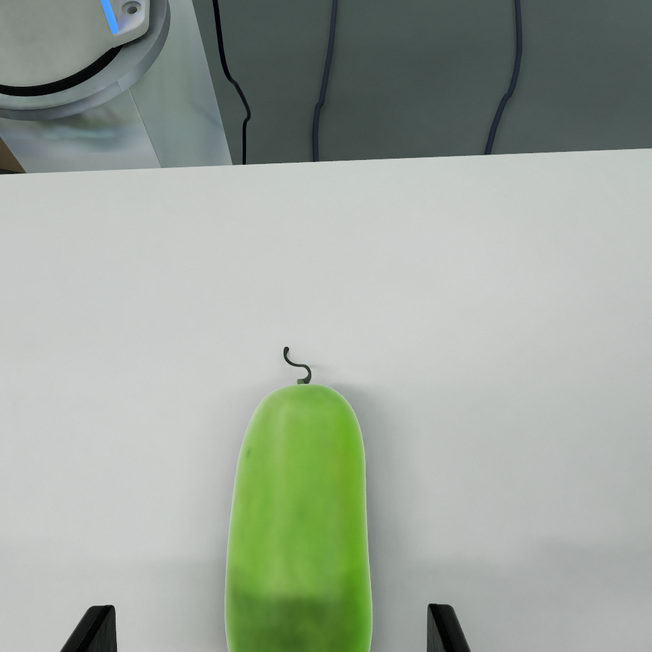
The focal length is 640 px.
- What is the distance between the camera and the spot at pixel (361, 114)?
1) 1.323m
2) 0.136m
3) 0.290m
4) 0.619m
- 1
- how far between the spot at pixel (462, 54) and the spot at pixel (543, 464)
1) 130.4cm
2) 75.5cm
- 1
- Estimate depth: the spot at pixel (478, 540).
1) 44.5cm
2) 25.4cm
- 2
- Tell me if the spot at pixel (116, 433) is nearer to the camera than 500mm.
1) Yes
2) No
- 1
